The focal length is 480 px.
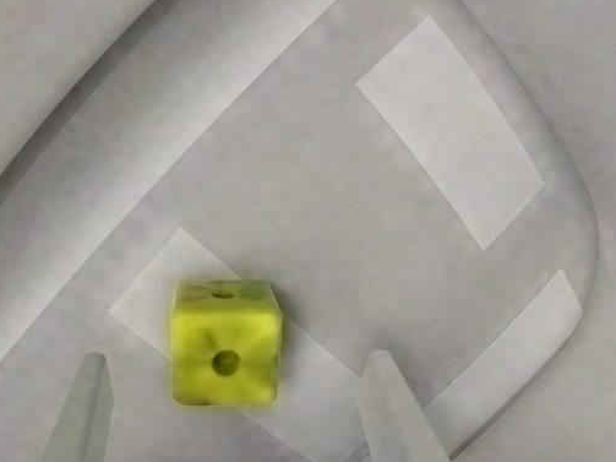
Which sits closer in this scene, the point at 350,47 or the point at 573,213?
the point at 350,47

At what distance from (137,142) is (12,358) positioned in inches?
3.99

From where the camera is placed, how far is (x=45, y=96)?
135mm

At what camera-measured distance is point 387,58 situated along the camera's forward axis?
0.17 m

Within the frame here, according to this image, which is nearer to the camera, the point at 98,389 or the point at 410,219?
the point at 98,389

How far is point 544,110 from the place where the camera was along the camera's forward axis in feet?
0.62

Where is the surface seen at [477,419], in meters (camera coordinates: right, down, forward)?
(0.087, 0.089, 0.218)

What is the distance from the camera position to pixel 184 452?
18.8 cm

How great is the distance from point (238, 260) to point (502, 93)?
0.416ft

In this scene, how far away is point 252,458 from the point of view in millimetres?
196

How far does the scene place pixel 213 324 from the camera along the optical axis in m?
0.14

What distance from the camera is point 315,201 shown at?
0.18 meters

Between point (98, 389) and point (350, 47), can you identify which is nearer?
point (98, 389)

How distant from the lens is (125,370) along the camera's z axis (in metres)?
0.17

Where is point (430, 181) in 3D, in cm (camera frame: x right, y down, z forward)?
(4.8, -1.9, 18.6)

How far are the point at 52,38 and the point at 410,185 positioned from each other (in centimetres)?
13.4

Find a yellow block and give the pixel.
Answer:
[218,347]

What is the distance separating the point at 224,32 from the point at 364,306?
0.378ft
